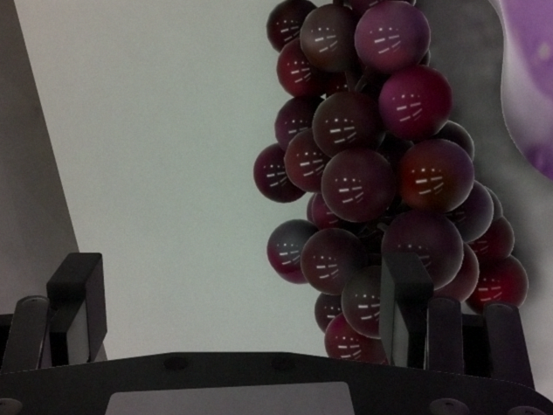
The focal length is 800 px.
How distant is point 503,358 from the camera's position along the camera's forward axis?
0.128 meters

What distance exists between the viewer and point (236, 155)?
332mm

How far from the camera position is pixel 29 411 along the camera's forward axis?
10.6 cm

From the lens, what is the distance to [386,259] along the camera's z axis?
0.169m

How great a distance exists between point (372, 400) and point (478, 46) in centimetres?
15.1

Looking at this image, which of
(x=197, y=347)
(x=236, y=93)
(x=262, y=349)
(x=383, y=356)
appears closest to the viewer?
(x=383, y=356)

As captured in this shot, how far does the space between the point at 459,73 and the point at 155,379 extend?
159 mm

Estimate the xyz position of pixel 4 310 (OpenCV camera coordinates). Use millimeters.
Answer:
(-159, 60, 467)

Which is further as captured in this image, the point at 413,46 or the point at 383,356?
the point at 383,356

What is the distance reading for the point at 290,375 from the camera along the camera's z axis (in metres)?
0.116

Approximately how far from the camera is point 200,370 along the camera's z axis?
11.7 cm

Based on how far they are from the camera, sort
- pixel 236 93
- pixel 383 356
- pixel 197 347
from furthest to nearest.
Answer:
pixel 197 347 → pixel 236 93 → pixel 383 356

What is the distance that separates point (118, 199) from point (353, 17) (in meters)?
0.235

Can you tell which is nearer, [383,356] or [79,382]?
[79,382]

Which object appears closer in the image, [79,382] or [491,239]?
[79,382]

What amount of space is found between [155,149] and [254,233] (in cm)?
7.5

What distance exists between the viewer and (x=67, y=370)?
0.383 feet

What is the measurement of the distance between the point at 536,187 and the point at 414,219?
0.062m

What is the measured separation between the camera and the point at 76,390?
0.366ft

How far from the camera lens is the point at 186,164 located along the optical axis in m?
0.361

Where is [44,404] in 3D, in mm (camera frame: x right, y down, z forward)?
(-31, 27, 108)

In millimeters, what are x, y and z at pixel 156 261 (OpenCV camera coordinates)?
(-60, 27, 403)

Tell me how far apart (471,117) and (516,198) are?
2.8cm
